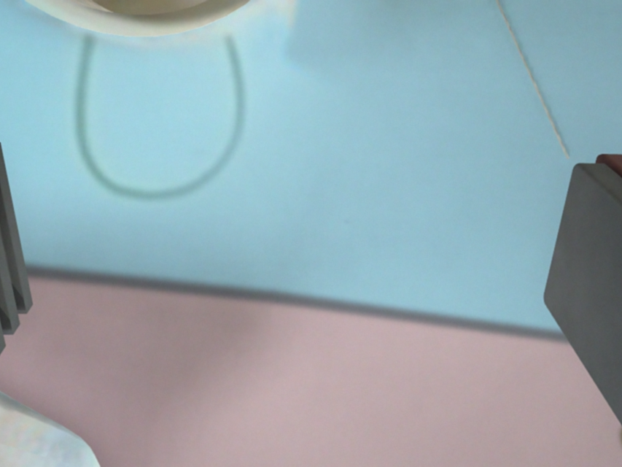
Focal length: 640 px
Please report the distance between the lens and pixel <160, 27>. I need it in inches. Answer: 4.9 in
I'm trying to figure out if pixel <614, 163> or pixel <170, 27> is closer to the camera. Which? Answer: pixel <614, 163>
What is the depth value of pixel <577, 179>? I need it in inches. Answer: 2.7 in
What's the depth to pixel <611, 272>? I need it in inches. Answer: 2.4 in
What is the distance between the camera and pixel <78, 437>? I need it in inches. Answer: 4.2 in
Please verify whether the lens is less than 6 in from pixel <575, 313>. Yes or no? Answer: yes
